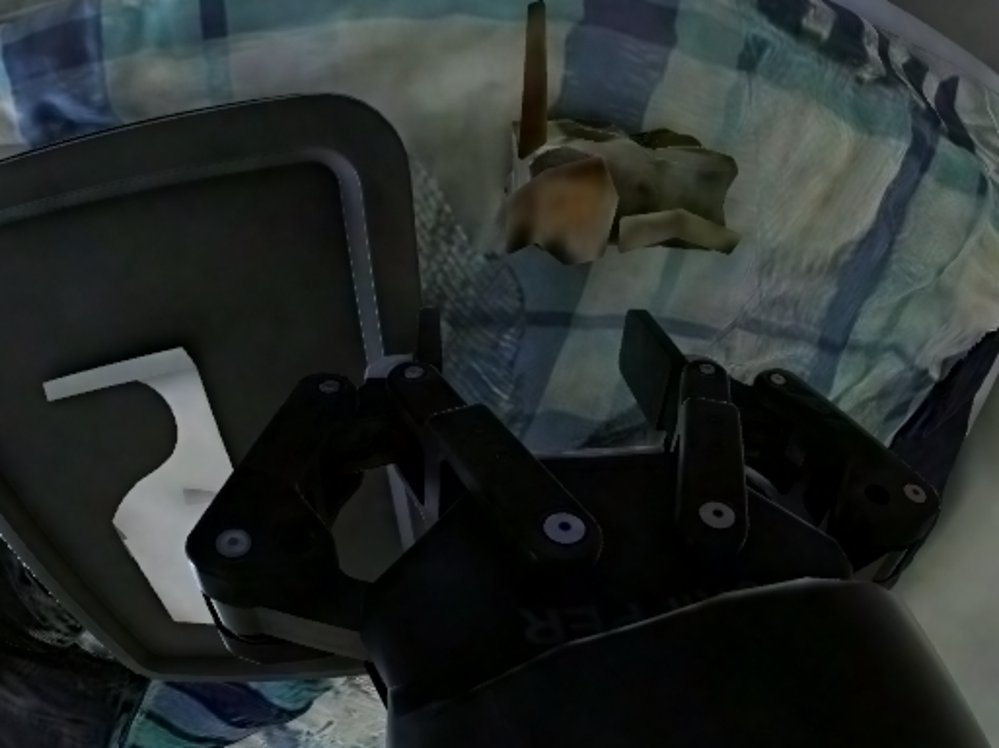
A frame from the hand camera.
> Could you tell me how far to the left or right the white card at (150, 534) is from the fingers? Give it in metres.
Roughly 0.182m left for the white card at (150, 534).
> In the direction the fingers point, how far is the white card at (150, 534) ahead of the jaws? Give it in metres.
That'd be 0.022m.
> What is the forward (approach-axis) distance from the jaw tips to the spot at (511, 131)? Give it in metres.
0.137m along the approach axis.
> How far ahead, along the approach direction, is the spot at (770, 291) from the gripper fingers? Give it in metres.
About 0.170m, forward only.
